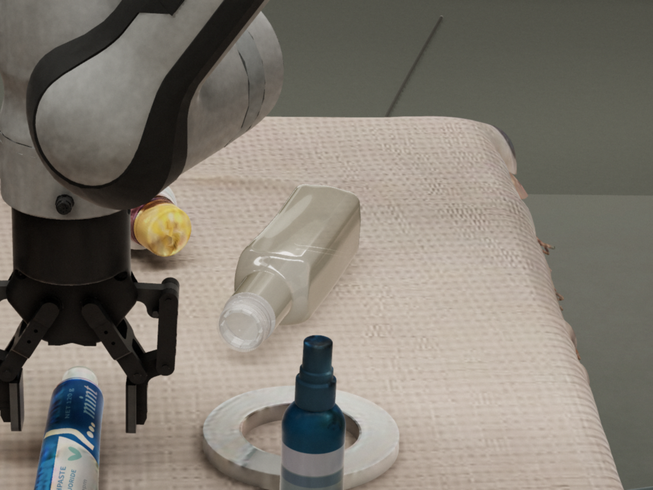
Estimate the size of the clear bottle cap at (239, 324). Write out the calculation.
Actual size ≈ 3.6 cm
Edges: (221, 311), (263, 341)
Size in the image = √((263 - 221)² + (341 - 311)²) = 52 px
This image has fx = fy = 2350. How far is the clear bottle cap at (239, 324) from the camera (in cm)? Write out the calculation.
Depth = focal length · actual size / size in the image = 2350 · 3.6 / 52 = 162.7 cm
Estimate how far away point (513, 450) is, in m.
1.60
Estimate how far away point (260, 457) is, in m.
1.55
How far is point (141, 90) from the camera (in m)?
1.28
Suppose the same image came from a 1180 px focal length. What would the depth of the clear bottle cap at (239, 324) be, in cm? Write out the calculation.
Depth = focal length · actual size / size in the image = 1180 · 3.6 / 52 = 81.7 cm
